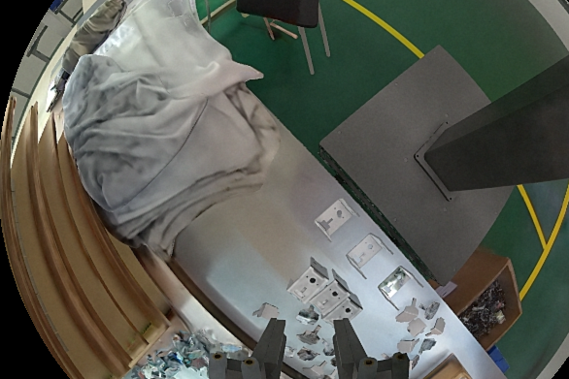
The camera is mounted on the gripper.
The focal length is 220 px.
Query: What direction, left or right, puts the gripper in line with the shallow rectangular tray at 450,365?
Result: From what I can see, right.
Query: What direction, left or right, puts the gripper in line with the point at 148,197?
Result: From what I can see, left.
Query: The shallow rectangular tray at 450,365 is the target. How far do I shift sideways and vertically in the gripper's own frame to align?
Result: It's 7.2 in to the right and 4.7 in down.
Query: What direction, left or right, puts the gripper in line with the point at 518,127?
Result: From what I can see, right.
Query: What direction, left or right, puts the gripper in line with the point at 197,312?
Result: From what I can see, left.
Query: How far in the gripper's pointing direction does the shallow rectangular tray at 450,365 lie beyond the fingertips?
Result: Approximately 1.1 in.
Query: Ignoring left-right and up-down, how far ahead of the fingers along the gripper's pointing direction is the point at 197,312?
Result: Close to 1.4 in.
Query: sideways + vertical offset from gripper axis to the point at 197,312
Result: In the tool frame, pointing the fingers straight at the point at 197,312 calls for a shift of 4.8 in to the left and 0.7 in down.
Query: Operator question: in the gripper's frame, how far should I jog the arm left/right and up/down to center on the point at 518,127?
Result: The in-plane displacement from the gripper axis to the point at 518,127 amounts to 12.3 in to the right and 8.2 in up.
